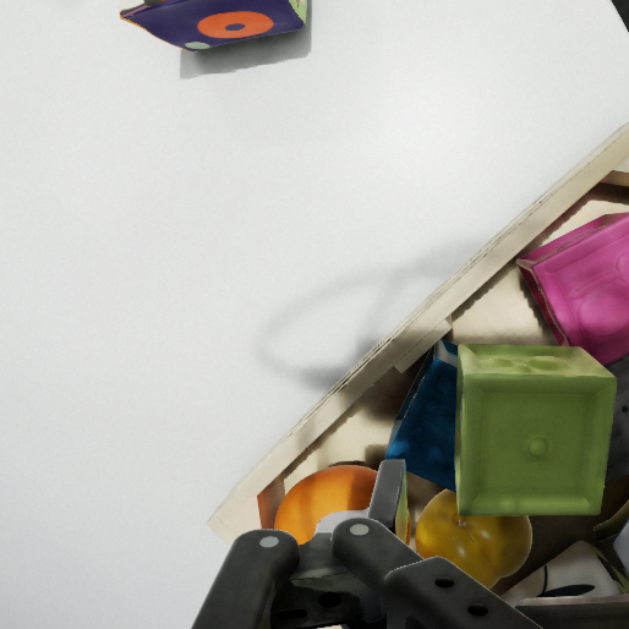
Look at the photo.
### Along the viewing direction, how far away is the light green cube seen at (524, 401)? (Unit: inches) Reply in plain English.
From where the picture was taken, the light green cube seen at (524, 401) is about 7.0 in away.

### Compute the norm of the vector from the light green cube seen at (524, 401) to the pink cube seen at (611, 305). (Unit: inches) Reply in plain English.
The light green cube seen at (524, 401) and the pink cube seen at (611, 305) are 2.9 in apart.

### Camera distance of the pink cube seen at (611, 305)? (Unit: inches) Reply in plain English.
From the viewpoint of this photo, the pink cube seen at (611, 305) is 8.4 in away.

### How far is the spot at pixel (535, 570) from me, looking through this camera? (Unit: inches) Reply in plain English.
From where the picture was taken, the spot at pixel (535, 570) is about 11.4 in away.

### Estimate how far from the lens the spot at pixel (483, 120) is. (Unit: inches) Reply in plain English.
The spot at pixel (483, 120) sits 10.5 in from the camera.

### Along the viewing direction, how far away is the spot at pixel (235, 45)? (Unit: inches) Reply in plain English.
The range from the camera to the spot at pixel (235, 45) is 11.4 in.

### Tell me the distance from the viewpoint to the spot at pixel (72, 197). (Unit: inches) Reply in plain English.
The camera sees the spot at pixel (72, 197) at a depth of 12.8 in.

